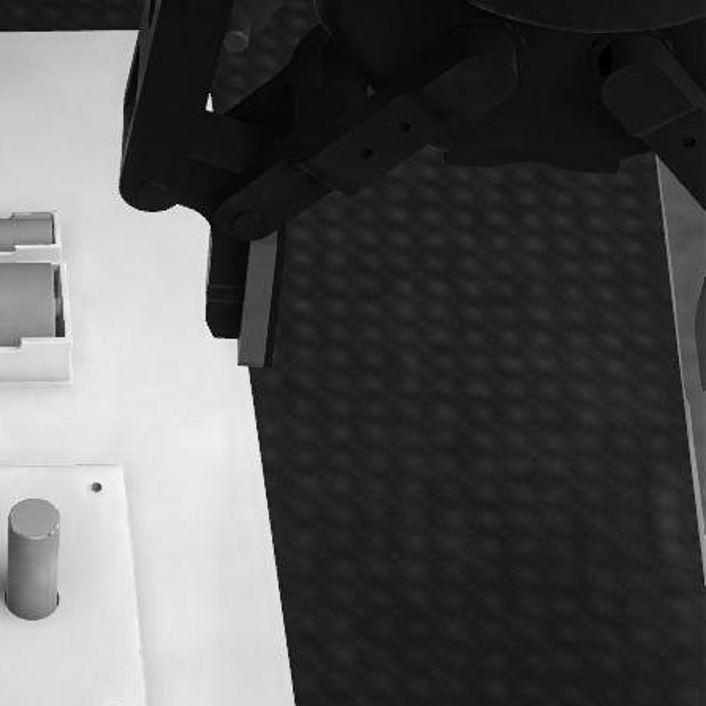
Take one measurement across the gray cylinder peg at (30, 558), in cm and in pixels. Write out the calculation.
Physical size ≈ 1.6 cm
Edges: (8, 558), (58, 560)
Size in the image = √((58 − 8)² + (560 − 558)²) = 50 px
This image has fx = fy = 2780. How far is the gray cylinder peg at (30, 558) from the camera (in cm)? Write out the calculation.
Distance from the camera = focal length × physical size ÷ size in the image = 2780 × 1.6 ÷ 50 = 89.0 cm
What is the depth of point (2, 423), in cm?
94.1
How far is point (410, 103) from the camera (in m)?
0.482
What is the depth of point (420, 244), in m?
1.013
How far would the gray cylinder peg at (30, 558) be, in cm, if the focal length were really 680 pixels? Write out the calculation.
Distance from the camera = focal length × physical size ÷ size in the image = 680 × 1.6 ÷ 50 = 21.8 cm
